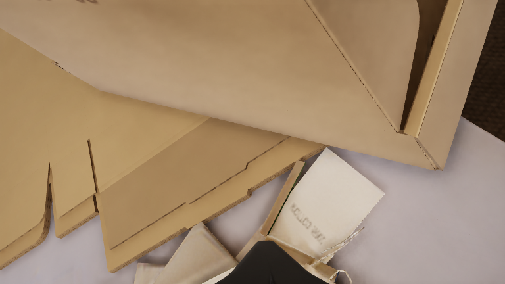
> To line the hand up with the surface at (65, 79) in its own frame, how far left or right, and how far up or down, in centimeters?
18.1 cm left and 3.7 cm down
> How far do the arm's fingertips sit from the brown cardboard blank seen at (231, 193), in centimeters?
approx. 20.5 cm
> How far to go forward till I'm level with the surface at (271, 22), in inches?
approx. 2.7 in
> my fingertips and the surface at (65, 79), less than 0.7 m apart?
yes
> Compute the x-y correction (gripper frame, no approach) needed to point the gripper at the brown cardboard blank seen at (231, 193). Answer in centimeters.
1.7 cm left and 7.5 cm down
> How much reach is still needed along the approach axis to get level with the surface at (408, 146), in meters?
approx. 0.120 m
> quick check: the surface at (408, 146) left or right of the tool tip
right
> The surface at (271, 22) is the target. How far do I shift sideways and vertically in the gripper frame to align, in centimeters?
0.3 cm right and 5.1 cm up
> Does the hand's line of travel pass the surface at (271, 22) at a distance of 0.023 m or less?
no
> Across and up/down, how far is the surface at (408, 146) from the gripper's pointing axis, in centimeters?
7.2 cm right and 1.5 cm down
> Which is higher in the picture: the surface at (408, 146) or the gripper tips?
the surface at (408, 146)
